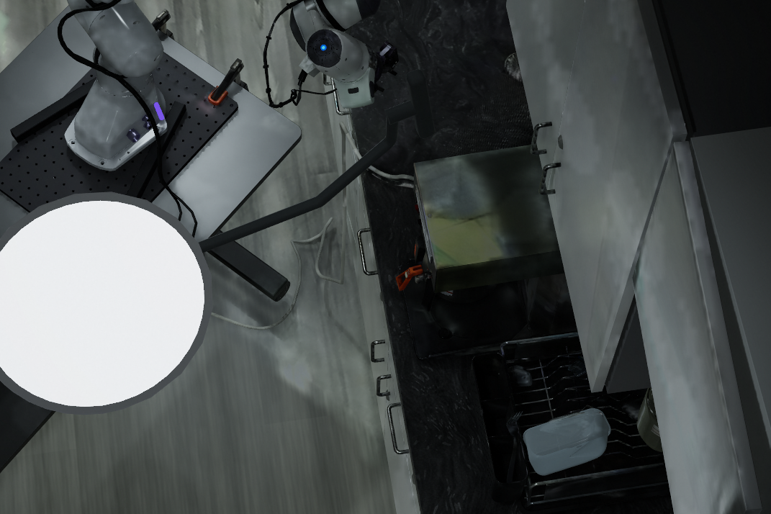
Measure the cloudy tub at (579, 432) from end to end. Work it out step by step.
Actual span ≈ 16.2 cm
Edges: (528, 454), (610, 428)
Span in the image = √((610 − 528)² + (454 − 428)²) = 86 px
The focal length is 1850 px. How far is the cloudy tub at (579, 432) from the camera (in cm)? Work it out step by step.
Distance from the camera = focal length × actual span ÷ span in the image = 1850 × 16.2 ÷ 86 = 348.5 cm
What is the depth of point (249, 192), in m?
3.807
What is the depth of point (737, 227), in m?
2.269
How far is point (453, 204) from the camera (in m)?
3.319
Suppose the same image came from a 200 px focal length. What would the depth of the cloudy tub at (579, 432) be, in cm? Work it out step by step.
Distance from the camera = focal length × actual span ÷ span in the image = 200 × 16.2 ÷ 86 = 37.7 cm
